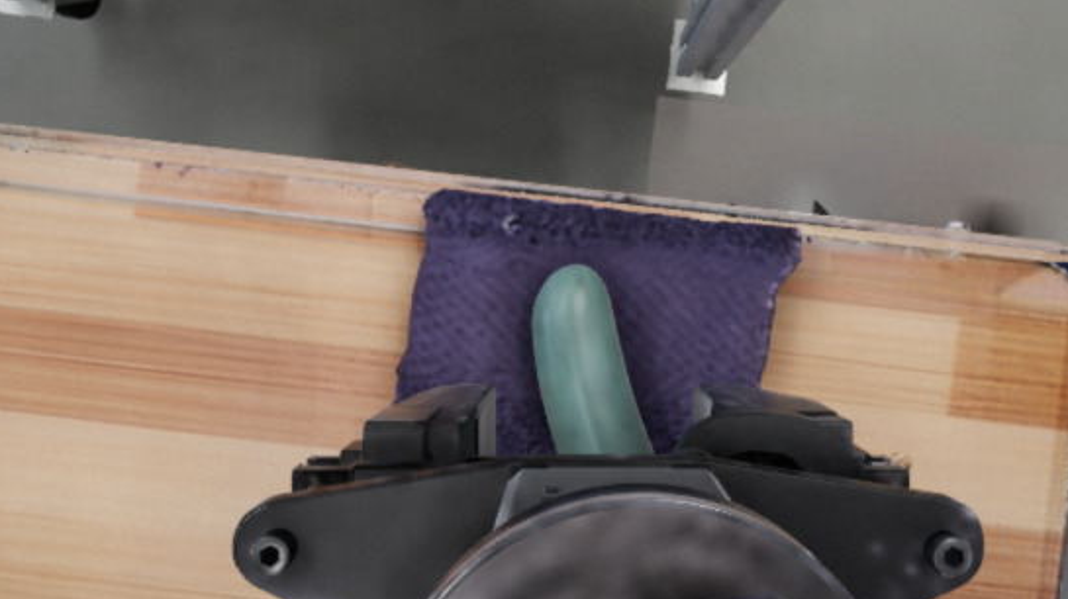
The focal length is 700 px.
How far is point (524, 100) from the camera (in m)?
0.73
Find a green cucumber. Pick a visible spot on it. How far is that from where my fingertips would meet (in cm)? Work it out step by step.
Where the fingertips would meet: at (594, 430), depth ≈ 16.0 cm
Green cucumber: at (594, 368), depth ≈ 17.5 cm
Forward = object depth − fingertip depth = 17.5 − 16.0 = 1.5 cm
Right of the fingertips ≈ 0.1 cm
Down from the fingertips ≈ -1.2 cm
Straight-line distance = √(forward² + right² + down²) = √(1.5² + 0.1² + (-1.2)²) = 1.9 cm
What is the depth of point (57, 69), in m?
0.73
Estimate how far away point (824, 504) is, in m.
0.10
